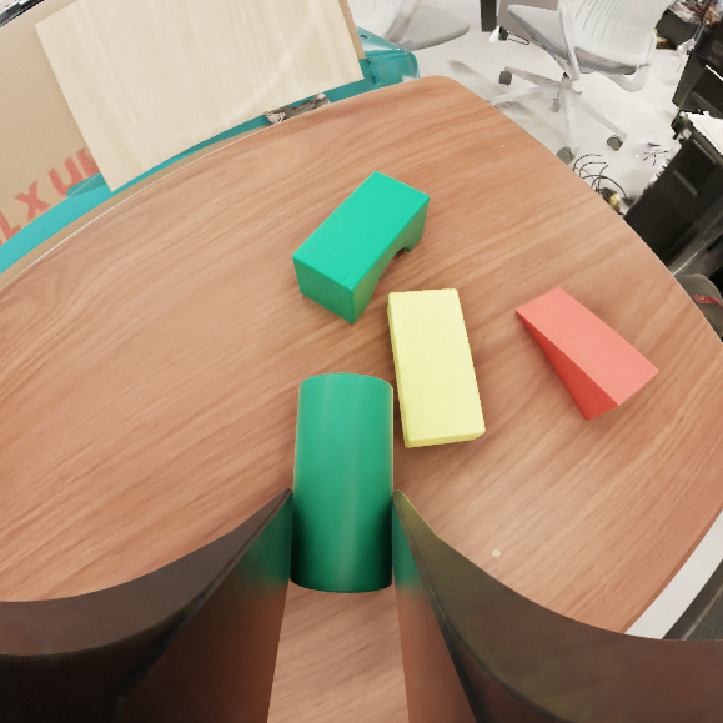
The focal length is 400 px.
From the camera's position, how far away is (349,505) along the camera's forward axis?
9.9 cm

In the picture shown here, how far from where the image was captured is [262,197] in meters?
0.20

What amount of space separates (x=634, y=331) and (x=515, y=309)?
0.07m

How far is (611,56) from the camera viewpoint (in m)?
0.85

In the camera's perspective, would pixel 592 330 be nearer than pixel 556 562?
No

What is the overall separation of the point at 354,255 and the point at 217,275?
73 millimetres

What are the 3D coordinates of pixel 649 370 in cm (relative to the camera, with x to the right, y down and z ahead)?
(11.9, 0.3, 13.5)

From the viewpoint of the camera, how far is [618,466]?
0.481 feet

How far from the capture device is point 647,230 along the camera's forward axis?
0.92m

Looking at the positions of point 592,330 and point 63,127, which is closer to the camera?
point 592,330

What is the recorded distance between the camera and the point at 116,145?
21.8cm

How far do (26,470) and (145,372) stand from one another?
0.280ft

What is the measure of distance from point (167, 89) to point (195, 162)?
0.254 feet

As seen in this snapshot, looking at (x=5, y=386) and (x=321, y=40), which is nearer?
(x=5, y=386)

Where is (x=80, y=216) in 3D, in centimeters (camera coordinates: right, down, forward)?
(-20.7, -10.7, 23.0)

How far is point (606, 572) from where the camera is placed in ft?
0.43

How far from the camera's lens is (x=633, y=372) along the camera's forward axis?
0.448 ft
